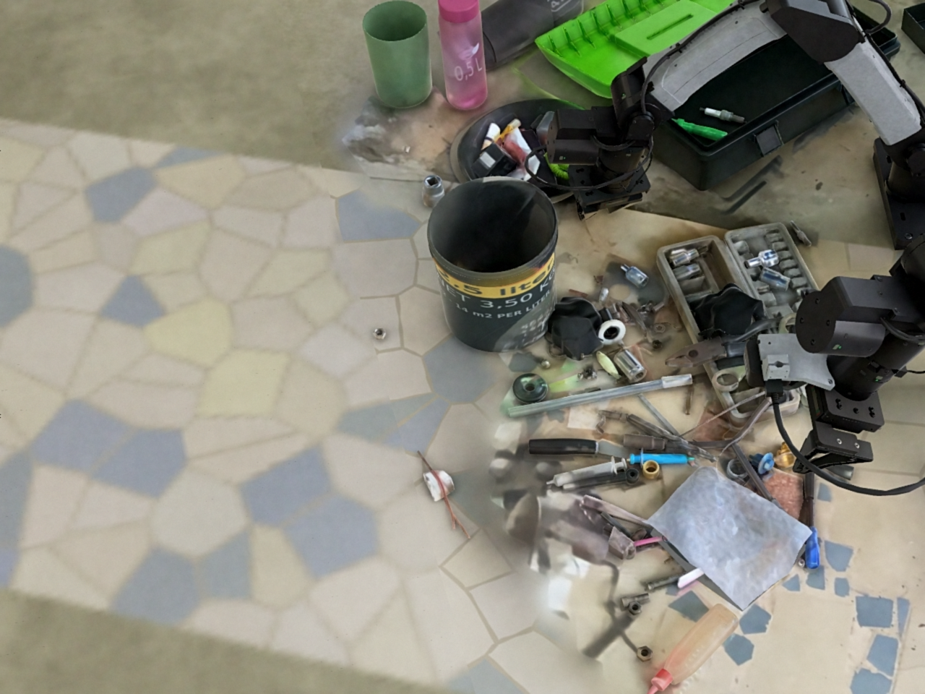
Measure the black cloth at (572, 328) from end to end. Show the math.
Real size ≈ 7.3 cm
Endpoints: (552, 340), (599, 313)
Size in pixels = √((599 - 552)² + (340 - 313)²) = 54 px
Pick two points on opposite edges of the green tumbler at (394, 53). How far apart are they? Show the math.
Real size ≈ 9.3 cm
Endpoints: (368, 56), (429, 51)
Size in pixels = √((429 - 368)² + (56 - 51)²) = 61 px
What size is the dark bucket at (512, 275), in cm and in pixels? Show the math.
Real size ≈ 23.3 cm
Endpoints: (492, 176), (492, 352)
Size in pixels = 352 - 176 = 176 px
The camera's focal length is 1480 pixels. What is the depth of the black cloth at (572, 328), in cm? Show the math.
Depth = focal length · real size / size in pixels = 1480 · 7.3 / 54 = 200.1 cm
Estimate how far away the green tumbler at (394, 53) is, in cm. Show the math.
Depth = focal length · real size / size in pixels = 1480 · 9.3 / 61 = 225.6 cm
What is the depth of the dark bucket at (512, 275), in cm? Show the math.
Depth = focal length · real size / size in pixels = 1480 · 23.3 / 176 = 195.9 cm
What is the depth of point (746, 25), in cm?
178.4
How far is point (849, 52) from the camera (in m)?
1.804
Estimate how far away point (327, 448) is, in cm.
190.7
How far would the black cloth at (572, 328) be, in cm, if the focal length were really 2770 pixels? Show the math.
Depth = focal length · real size / size in pixels = 2770 · 7.3 / 54 = 374.5 cm
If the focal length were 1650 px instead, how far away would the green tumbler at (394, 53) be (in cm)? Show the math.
Depth = focal length · real size / size in pixels = 1650 · 9.3 / 61 = 251.6 cm
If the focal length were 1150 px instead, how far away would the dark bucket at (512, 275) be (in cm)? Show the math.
Depth = focal length · real size / size in pixels = 1150 · 23.3 / 176 = 152.2 cm
